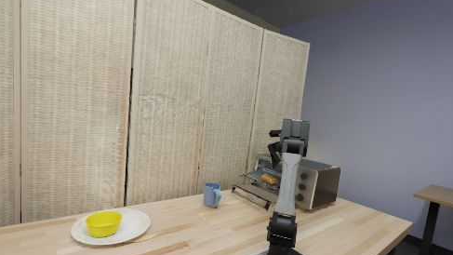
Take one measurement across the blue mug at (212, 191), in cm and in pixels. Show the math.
Actual span ~ 12.7 cm
Edge pixels: (212, 182), (212, 207)
Span in pixels = 207 - 182 = 25 px
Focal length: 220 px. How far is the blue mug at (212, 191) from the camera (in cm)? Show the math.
Depth = focal length * actual span / span in pixels = 220 * 12.7 / 25 = 111.8 cm
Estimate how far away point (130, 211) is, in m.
0.90
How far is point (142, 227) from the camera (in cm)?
79.1
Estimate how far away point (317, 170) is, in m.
1.09
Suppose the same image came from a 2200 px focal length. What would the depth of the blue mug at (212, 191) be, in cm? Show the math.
Depth = focal length * actual span / span in pixels = 2200 * 12.7 / 25 = 1117.6 cm
